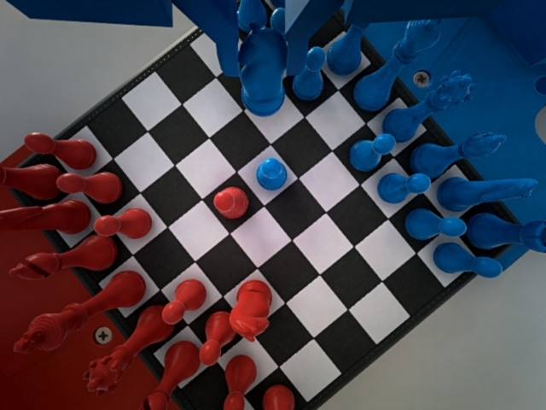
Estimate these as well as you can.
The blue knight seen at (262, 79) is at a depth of 0.067 m.
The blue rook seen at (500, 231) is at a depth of 0.088 m.
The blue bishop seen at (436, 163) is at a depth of 0.091 m.
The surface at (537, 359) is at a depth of 0.116 m.
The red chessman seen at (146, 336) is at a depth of 0.084 m.
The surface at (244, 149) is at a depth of 0.101 m.
